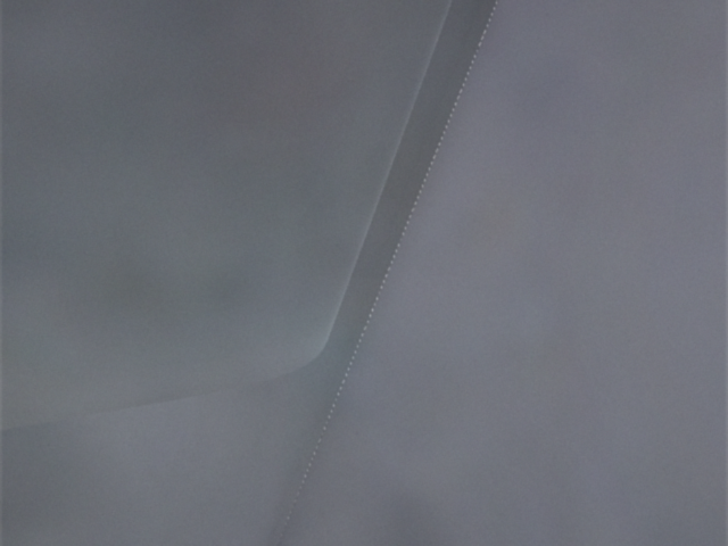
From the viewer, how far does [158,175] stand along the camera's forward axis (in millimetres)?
331

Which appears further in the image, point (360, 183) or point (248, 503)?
point (248, 503)

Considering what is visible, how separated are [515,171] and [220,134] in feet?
0.382

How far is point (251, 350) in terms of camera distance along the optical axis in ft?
1.307

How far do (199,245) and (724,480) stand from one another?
0.163 m

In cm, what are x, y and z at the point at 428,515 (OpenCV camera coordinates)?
(2.4, 9.2, 46.8)

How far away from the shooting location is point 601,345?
383mm

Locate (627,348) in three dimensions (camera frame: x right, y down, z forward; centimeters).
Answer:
(8.0, 2.3, 37.4)

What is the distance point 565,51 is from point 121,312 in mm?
157

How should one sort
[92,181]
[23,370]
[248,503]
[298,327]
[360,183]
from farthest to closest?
[248,503] → [298,327] → [360,183] → [23,370] → [92,181]

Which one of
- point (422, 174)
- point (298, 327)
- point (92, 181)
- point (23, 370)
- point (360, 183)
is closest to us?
point (92, 181)

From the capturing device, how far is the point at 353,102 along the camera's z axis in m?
0.352

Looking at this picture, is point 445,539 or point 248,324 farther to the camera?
point 445,539

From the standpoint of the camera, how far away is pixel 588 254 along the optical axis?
384mm

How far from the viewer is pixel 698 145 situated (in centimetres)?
34.4

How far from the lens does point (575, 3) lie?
37.9 cm

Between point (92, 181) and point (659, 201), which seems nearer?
point (92, 181)

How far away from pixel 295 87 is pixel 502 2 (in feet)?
0.335

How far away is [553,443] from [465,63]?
0.131 m

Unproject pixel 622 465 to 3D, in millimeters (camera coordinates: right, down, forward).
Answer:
(80, 59, 381)

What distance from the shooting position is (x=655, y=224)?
1.182 feet

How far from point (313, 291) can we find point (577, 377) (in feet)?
0.290

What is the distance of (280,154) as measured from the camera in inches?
13.75
